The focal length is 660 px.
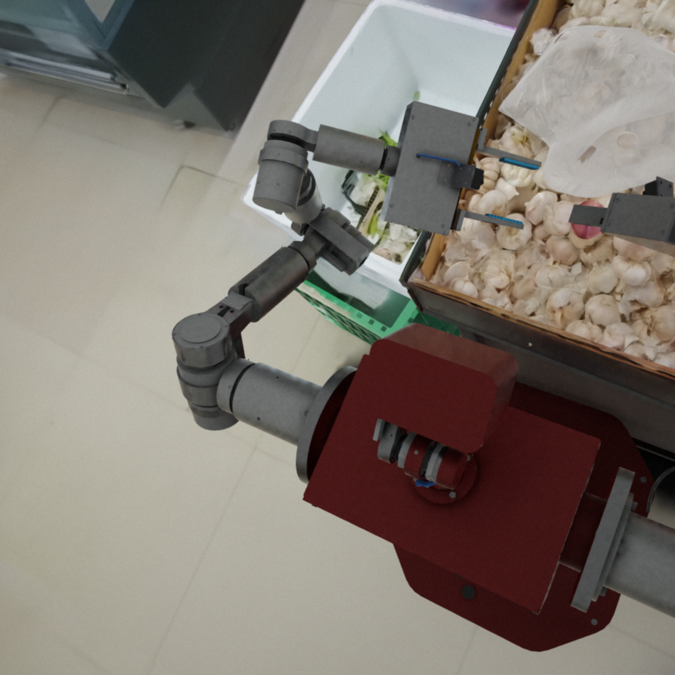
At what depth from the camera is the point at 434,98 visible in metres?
1.756

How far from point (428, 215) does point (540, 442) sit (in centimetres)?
31.0

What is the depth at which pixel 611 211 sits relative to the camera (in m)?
0.713

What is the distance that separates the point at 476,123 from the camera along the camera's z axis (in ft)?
2.605

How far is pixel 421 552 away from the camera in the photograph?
66.2 centimetres

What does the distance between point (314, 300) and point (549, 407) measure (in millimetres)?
694

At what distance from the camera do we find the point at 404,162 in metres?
0.795

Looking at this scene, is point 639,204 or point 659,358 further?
point 659,358

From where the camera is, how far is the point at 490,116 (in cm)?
108.7

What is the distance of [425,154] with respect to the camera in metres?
0.785

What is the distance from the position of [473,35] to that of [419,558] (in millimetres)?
1181

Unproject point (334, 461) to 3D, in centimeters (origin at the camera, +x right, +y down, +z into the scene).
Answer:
(-0.3, 13.4, 71.8)

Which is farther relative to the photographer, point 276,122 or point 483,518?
point 276,122

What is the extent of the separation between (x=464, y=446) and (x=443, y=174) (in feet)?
1.316

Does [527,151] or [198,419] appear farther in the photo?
[527,151]

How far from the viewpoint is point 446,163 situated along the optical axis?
79.8 centimetres

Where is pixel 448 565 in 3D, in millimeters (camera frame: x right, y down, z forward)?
(109, 224, 650)
